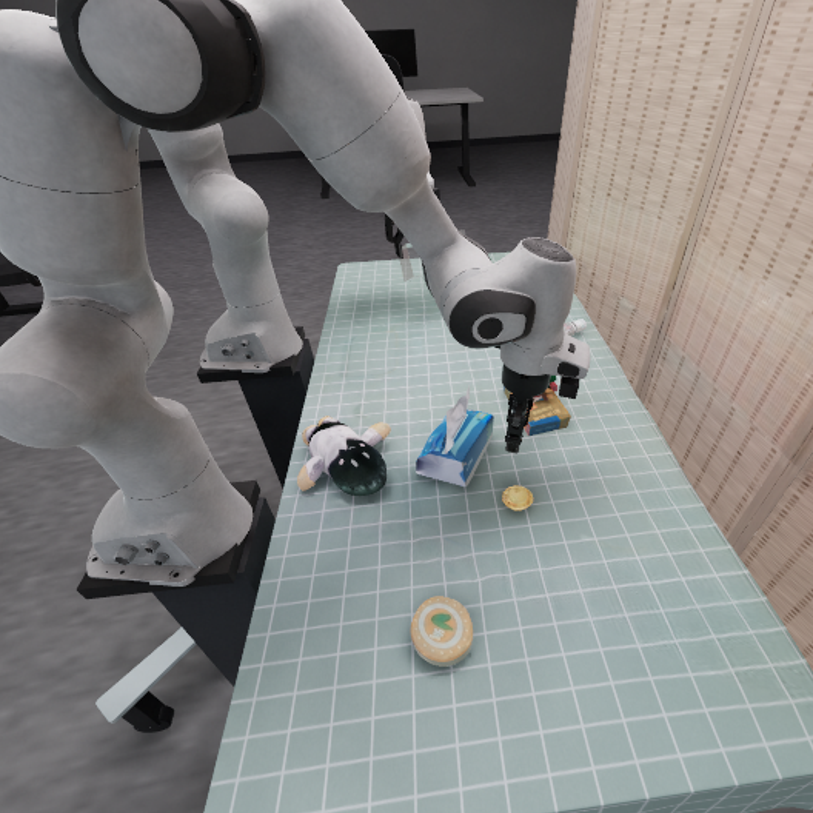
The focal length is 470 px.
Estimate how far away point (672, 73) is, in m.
1.12
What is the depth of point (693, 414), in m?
1.30
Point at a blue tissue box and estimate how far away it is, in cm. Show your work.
Position in the image: (439, 468)
Edges: (438, 479), (473, 409)
Apparent size = √((473 − 438)² + (479 − 409)²) = 78 px
Real size ≈ 14.1 cm
Distance from the camera = focal length × real size / apparent size = 470 × 14.1 / 78 = 85.0 cm
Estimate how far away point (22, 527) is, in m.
1.64
